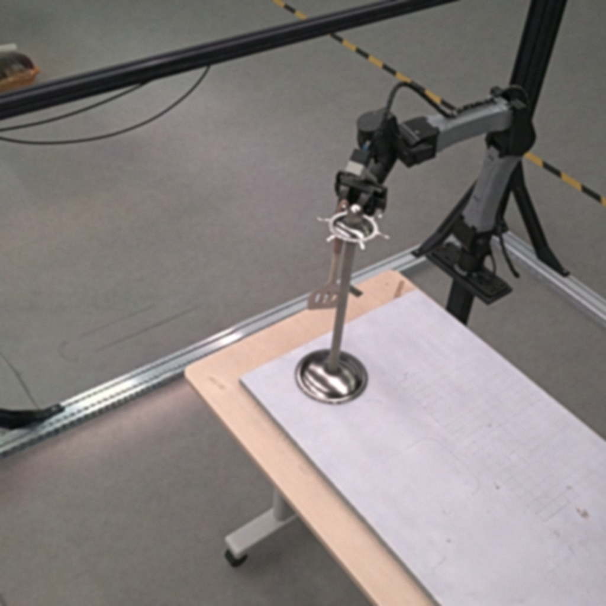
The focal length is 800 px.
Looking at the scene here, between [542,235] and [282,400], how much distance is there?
167.0cm

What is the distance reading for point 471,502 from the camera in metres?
1.44

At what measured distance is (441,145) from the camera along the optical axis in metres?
1.55

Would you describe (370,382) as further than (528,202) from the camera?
No

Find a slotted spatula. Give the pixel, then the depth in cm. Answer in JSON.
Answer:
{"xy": [328, 305], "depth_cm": 164.3}

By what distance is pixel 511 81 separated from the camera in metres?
2.69

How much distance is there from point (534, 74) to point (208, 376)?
163.0cm

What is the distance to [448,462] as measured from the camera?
59.26 inches

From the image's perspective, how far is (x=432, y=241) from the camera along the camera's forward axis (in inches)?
115.26

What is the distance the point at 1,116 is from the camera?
5.460 feet

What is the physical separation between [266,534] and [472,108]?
1.13 meters

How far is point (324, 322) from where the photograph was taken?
179.0 centimetres

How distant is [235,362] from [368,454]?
14.12 inches

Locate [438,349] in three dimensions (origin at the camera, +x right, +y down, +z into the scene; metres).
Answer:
(0.293, 0.100, 1.722)

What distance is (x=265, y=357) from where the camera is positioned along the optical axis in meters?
1.70

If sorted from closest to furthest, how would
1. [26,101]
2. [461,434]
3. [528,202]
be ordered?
[461,434] < [26,101] < [528,202]

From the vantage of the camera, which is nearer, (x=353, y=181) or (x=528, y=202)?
(x=353, y=181)

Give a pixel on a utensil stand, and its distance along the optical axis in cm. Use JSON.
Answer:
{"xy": [344, 374], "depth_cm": 162.5}

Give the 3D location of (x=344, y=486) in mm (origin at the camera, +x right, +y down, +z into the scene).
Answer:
(75, 334, 1451)
